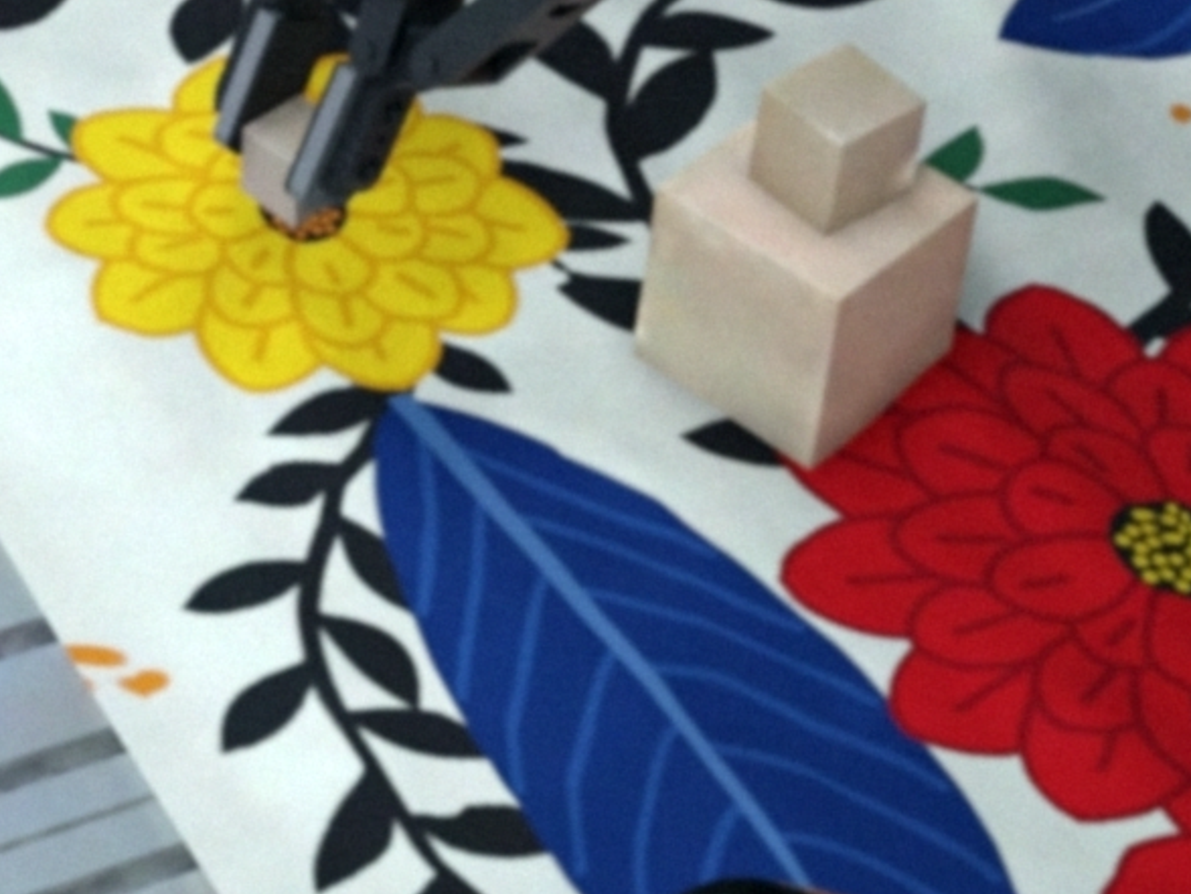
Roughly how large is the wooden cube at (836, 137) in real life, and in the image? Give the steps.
Actual size ≈ 4.3 cm
Opposite edges: (784, 206), (888, 70)
Size in the image = √((888 − 784)² + (206 − 70)²) = 171 px
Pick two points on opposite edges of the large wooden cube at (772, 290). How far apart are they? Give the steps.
Actual size ≈ 8.4 cm
Opposite edges: (647, 257), (951, 337)
Size in the image = √((951 − 647)² + (337 − 257)²) = 314 px
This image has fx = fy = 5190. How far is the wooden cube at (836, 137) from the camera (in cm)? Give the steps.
Distance from the camera = focal length × actual size / size in the image = 5190 × 4.3 / 171 = 130.5 cm
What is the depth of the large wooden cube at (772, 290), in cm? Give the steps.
Distance from the camera = focal length × actual size / size in the image = 5190 × 8.4 / 314 = 138.8 cm
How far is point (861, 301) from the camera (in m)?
1.294
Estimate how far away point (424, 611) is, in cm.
127.2
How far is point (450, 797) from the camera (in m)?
1.223
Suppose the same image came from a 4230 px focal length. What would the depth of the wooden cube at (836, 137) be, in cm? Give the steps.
Distance from the camera = focal length × actual size / size in the image = 4230 × 4.3 / 171 = 106.4 cm
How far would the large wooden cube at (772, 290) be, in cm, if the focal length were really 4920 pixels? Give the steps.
Distance from the camera = focal length × actual size / size in the image = 4920 × 8.4 / 314 = 131.6 cm
